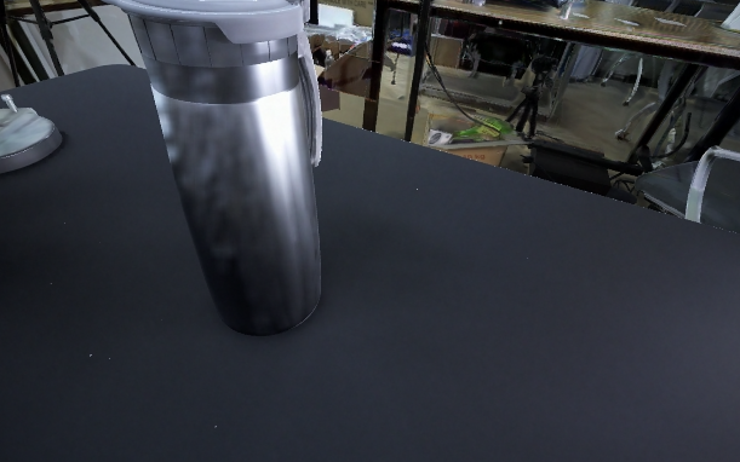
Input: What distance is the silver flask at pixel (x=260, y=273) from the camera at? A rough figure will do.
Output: That's 24 cm.
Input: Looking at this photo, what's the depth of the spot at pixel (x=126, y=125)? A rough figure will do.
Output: The spot at pixel (x=126, y=125) sits about 55 cm away.
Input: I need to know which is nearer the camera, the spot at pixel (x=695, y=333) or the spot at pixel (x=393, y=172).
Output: Looks like the spot at pixel (x=695, y=333).
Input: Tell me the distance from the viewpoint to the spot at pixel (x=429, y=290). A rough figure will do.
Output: It's about 34 cm away.
